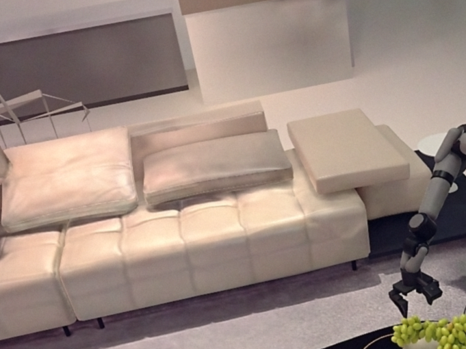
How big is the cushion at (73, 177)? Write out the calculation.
True size ≈ 63.0 cm
Opposite edges: (2, 191), (132, 166)
Apparent size = √((132 - 2)² + (191 - 166)²) = 132 px
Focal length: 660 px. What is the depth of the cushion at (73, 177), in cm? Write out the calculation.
Distance from the camera = focal length × true size / apparent size = 660 × 63.0 / 132 = 315.0 cm
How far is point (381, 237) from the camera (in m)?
3.221
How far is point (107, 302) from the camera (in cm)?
293.9
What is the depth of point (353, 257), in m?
3.095
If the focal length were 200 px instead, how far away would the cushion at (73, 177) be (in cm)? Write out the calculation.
Distance from the camera = focal length × true size / apparent size = 200 × 63.0 / 132 = 95.5 cm
